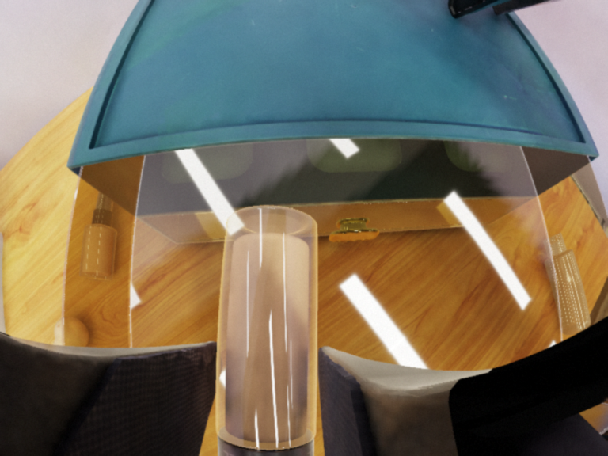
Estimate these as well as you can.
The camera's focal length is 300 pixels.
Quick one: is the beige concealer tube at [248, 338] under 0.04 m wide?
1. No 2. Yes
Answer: 2
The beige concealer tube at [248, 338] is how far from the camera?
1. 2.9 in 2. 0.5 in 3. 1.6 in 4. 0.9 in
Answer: 1
